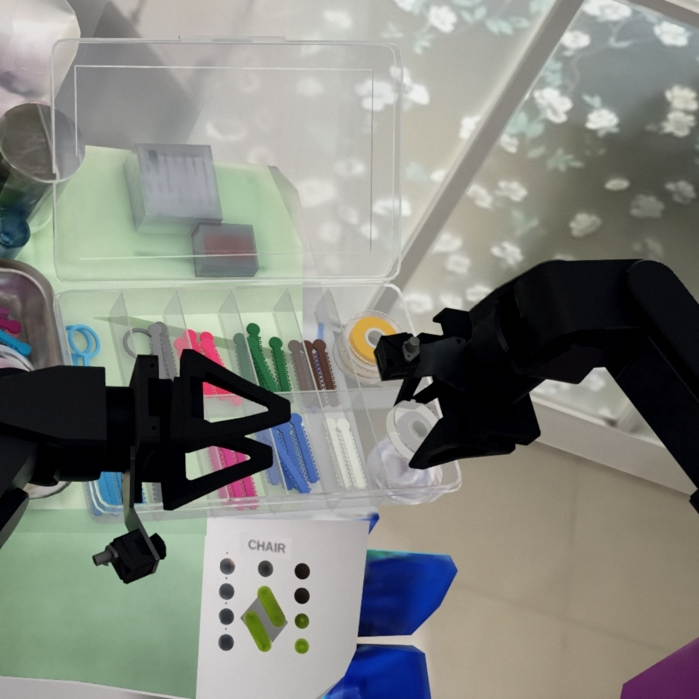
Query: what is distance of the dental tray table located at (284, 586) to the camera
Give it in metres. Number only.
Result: 2.11
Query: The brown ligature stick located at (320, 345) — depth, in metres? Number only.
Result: 2.20
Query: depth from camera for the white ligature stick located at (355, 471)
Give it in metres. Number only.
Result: 2.15
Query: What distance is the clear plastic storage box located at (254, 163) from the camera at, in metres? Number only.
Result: 2.17
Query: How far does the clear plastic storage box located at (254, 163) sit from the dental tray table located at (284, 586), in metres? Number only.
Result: 0.33
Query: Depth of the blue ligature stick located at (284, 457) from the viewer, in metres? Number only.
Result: 2.13
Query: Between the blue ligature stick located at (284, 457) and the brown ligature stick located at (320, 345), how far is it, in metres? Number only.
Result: 0.11
